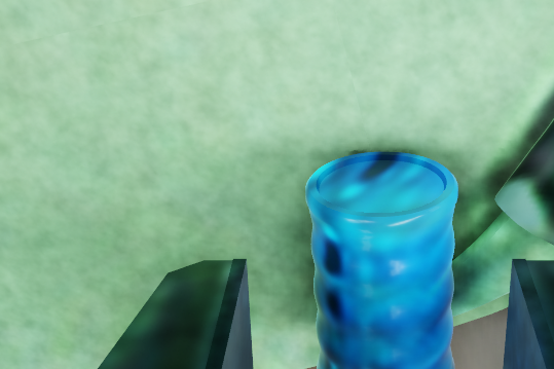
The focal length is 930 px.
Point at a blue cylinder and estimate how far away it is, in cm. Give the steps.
Location: (388, 362)
Endpoints: (313, 286), (454, 286)
Span in pixels = 454 - 313 = 141 px
Actual span: about 2.1 cm
Depth = focal length * actual span / span in pixels = 930 * 2.1 / 141 = 13.9 cm
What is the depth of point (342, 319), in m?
0.135
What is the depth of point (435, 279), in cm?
13.4
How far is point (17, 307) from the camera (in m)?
0.160
